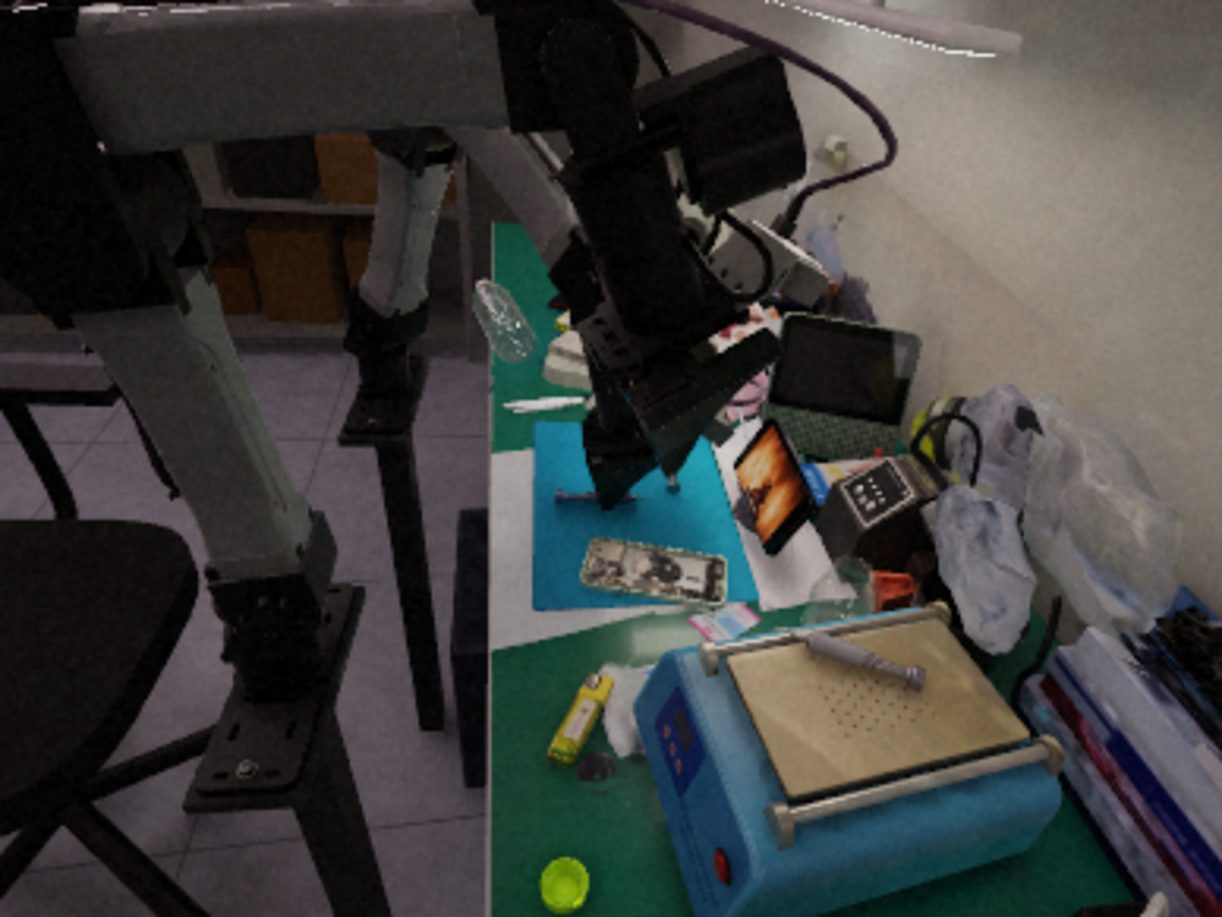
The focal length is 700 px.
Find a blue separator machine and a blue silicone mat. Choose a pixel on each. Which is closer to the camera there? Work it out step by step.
Blue separator machine: at (820, 820), depth ≈ 44.2 cm
Blue silicone mat: at (707, 534), depth ≈ 78.2 cm
Compare the depths: 44.2 < 78.2
Closer to the camera: blue separator machine
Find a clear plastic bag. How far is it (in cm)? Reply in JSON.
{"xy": [1094, 508], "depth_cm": 53.1}
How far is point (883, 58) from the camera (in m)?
1.01
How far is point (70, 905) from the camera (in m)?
1.07
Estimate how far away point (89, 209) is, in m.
0.32
